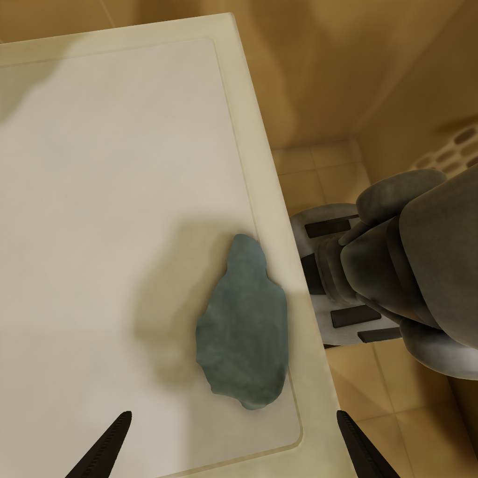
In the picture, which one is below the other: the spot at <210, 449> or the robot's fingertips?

The spot at <210, 449>

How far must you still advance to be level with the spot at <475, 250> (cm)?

6.2 cm

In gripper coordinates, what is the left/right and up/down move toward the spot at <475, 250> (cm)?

Right by 18.7 cm; up by 5.8 cm

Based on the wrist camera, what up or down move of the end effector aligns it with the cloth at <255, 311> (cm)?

Up by 1.9 cm

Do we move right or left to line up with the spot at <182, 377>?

Left

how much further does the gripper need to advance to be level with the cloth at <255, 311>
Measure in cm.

4.1 cm

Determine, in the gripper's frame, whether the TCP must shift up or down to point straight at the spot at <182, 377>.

Down

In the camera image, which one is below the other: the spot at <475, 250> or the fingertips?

The fingertips

